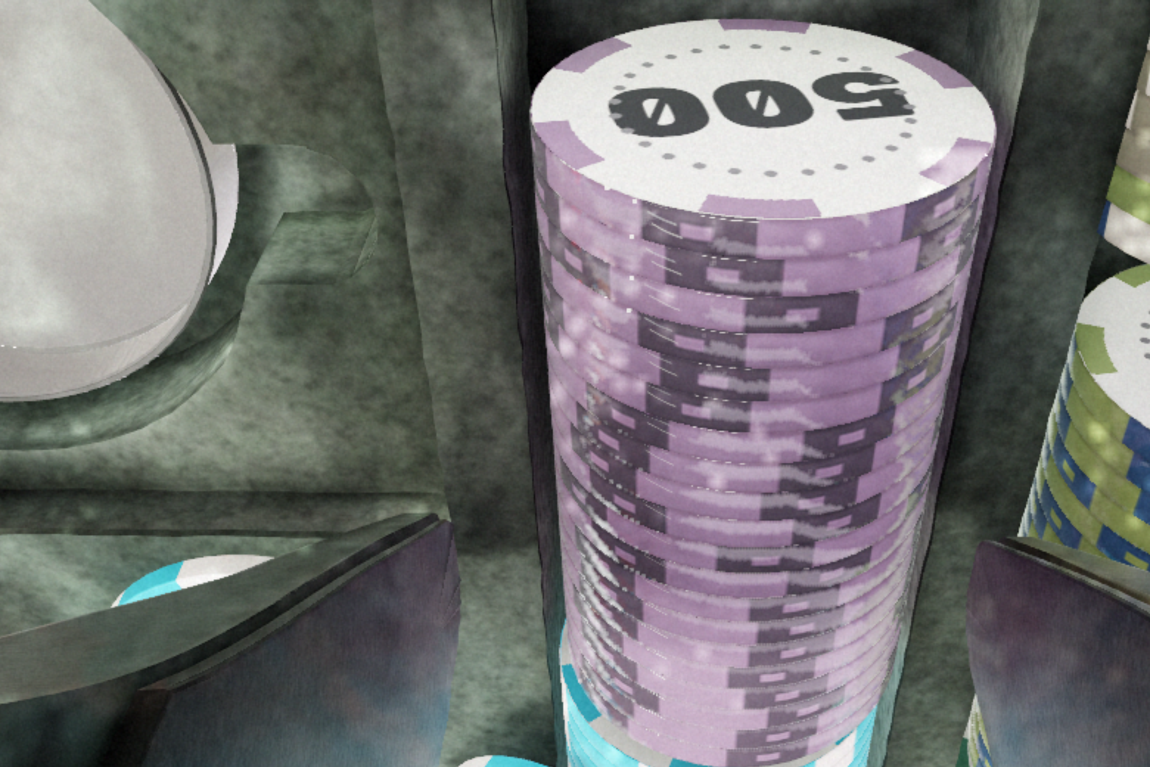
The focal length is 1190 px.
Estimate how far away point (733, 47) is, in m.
0.110
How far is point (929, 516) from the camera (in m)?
0.132
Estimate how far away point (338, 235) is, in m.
0.124
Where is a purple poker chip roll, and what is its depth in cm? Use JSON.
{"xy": [770, 136], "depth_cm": 9.6}
